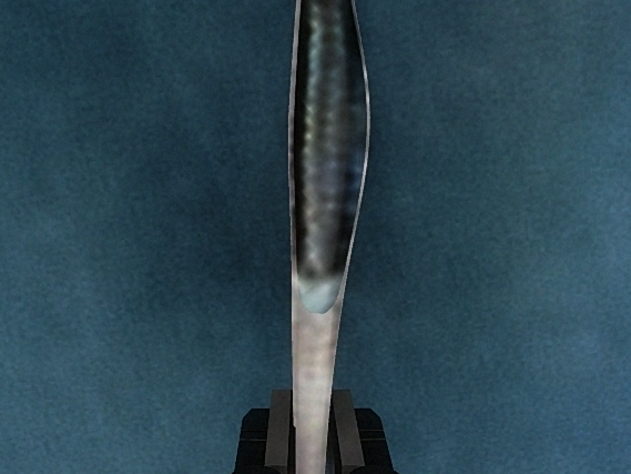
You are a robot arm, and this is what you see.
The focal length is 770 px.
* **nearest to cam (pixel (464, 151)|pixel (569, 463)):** pixel (464, 151)
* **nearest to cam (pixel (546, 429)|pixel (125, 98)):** pixel (125, 98)
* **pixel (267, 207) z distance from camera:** 23.9cm
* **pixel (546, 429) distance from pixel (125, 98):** 17.6cm
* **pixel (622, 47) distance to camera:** 22.6cm
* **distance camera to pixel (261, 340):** 25.4cm
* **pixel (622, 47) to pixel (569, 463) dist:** 14.1cm
